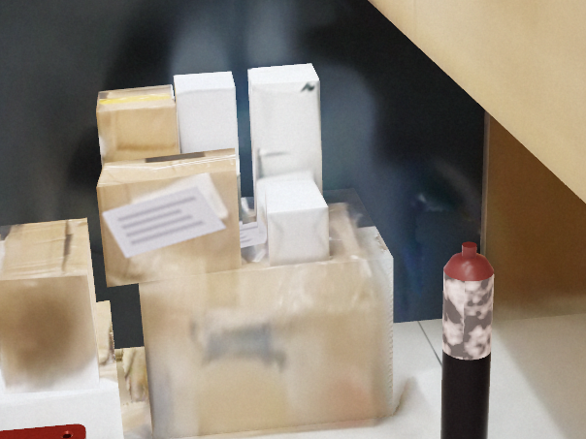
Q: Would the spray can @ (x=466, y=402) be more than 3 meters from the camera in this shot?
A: No
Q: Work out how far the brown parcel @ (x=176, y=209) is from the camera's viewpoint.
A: 1.39 meters
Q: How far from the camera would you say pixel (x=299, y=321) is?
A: 1.48 meters
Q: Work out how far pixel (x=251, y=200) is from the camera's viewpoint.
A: 1.67 meters
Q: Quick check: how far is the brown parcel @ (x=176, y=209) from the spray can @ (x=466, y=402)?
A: 0.45 meters
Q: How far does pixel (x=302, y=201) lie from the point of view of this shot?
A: 1.46 meters
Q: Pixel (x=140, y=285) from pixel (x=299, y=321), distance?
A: 0.22 meters
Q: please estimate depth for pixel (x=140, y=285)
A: 1.43 meters
